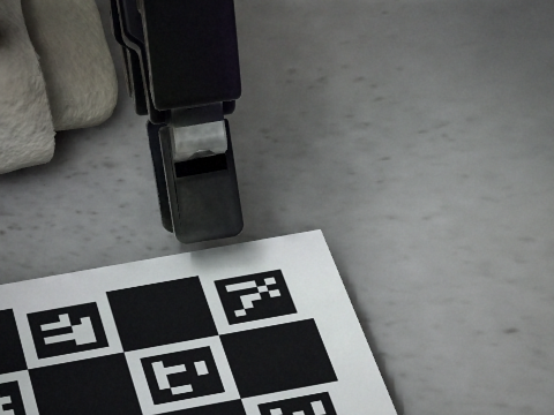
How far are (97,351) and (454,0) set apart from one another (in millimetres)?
271

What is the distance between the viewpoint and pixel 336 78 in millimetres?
974

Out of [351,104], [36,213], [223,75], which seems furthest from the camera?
[351,104]

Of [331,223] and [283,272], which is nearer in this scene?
[283,272]

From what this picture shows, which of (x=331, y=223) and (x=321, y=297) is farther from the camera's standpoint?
(x=331, y=223)

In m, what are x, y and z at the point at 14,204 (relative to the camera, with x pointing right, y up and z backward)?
(-0.090, 0.001, -0.906)

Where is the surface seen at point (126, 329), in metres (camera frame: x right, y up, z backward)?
(-0.047, -0.038, -0.821)

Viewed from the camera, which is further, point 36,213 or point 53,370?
point 36,213

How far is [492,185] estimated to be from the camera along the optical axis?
926mm

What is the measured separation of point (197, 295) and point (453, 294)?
0.309 feet

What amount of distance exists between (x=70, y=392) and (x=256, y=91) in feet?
0.662

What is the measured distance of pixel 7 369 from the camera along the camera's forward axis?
0.808 m

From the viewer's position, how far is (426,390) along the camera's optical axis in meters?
0.837

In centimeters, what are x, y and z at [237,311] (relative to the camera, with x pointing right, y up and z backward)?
(-1.2, -3.3, -82.6)

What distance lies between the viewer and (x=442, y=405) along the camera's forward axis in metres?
0.832

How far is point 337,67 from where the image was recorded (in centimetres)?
98.0

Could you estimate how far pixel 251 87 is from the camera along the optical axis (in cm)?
96.8

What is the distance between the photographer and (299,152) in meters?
0.936

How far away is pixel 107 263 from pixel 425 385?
0.119m

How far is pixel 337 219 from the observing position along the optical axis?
906 mm

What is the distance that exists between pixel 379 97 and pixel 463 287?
11.2 centimetres

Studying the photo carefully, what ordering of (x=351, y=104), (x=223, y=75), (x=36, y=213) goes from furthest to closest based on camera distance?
(x=351, y=104) → (x=36, y=213) → (x=223, y=75)

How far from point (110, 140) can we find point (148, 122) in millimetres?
74
